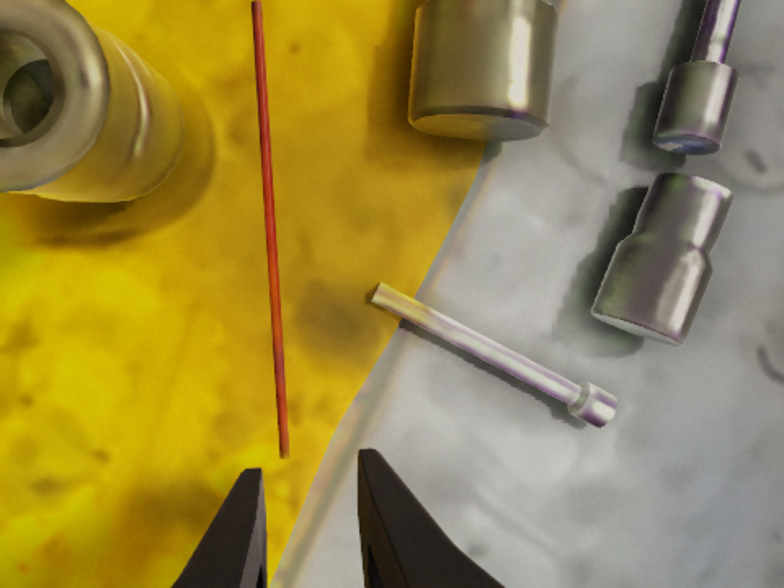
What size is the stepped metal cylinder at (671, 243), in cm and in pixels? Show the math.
Physical span ≈ 3.6 cm
Opposite edges: (635, 334), (698, 176)
Span in pixels = √((698 − 635)² + (334 − 176)²) = 170 px
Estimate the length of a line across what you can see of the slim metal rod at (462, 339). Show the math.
Physical span ≈ 6.2 cm
Opposite edges: (371, 294), (613, 415)
Span in pixels = √((613 − 371)² + (415 − 294)²) = 271 px
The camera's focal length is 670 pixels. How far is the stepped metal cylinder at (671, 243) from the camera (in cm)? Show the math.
Distance = focal length × physical span / span in pixels = 670 × 3.6 / 170 = 14.2 cm
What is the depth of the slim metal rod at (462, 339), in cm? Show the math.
Distance = focal length × physical span / span in pixels = 670 × 6.2 / 271 = 15.3 cm
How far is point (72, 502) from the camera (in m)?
0.154
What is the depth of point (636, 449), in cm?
16.1
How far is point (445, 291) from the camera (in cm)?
15.7
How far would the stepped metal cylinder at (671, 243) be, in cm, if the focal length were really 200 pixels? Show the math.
Distance = focal length × physical span / span in pixels = 200 × 3.6 / 170 = 4.2 cm
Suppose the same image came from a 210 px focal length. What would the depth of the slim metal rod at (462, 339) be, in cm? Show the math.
Distance = focal length × physical span / span in pixels = 210 × 6.2 / 271 = 4.8 cm
